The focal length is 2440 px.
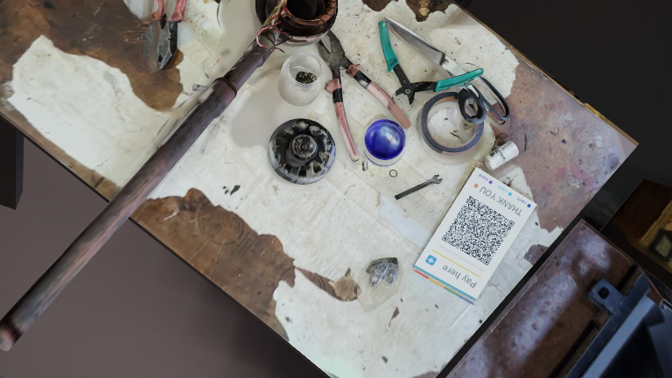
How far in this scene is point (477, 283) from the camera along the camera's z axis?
172.17 inches

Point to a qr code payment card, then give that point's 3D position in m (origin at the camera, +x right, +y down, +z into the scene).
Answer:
(461,250), at (0.226, 0.111, 4.389)

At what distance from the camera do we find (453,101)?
4472mm

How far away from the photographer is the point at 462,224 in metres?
4.404

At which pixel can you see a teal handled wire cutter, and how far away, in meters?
(409, 91), 4.455 meters

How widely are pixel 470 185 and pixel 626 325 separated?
1.301 ft

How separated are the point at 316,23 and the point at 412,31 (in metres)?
0.199

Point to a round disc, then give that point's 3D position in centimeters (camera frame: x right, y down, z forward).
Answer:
(312, 143), at (-4.2, -8.3, 438.3)

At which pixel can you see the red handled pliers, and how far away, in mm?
(169,31), 4431 mm

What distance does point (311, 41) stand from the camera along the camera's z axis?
441.5 cm

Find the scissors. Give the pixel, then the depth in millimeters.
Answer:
(475, 96), 4457 millimeters

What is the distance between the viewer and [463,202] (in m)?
4.416

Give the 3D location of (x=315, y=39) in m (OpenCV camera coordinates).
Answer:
(-0.037, -0.270, 4.417)

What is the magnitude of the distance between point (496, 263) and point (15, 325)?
867 mm

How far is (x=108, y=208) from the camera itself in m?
4.292

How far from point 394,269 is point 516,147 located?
325 mm

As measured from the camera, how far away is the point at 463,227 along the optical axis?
14.442 ft

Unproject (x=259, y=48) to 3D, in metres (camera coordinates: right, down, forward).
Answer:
(-0.138, -0.253, 4.382)

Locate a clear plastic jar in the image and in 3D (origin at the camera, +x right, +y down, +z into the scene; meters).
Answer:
[296,98], at (-0.072, -0.163, 4.385)

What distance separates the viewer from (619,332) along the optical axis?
167.65 inches
